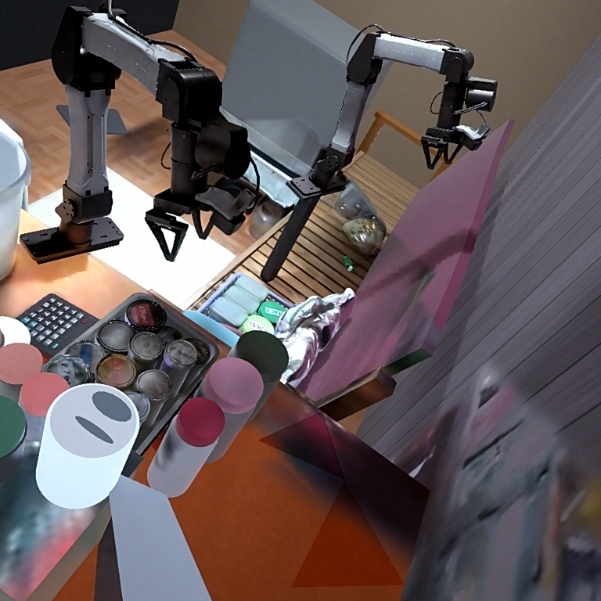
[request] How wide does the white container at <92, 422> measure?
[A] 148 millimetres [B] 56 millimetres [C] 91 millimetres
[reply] [C]
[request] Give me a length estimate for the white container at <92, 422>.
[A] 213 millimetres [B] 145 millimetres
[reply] [B]
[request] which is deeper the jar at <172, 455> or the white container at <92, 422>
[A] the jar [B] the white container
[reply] [A]
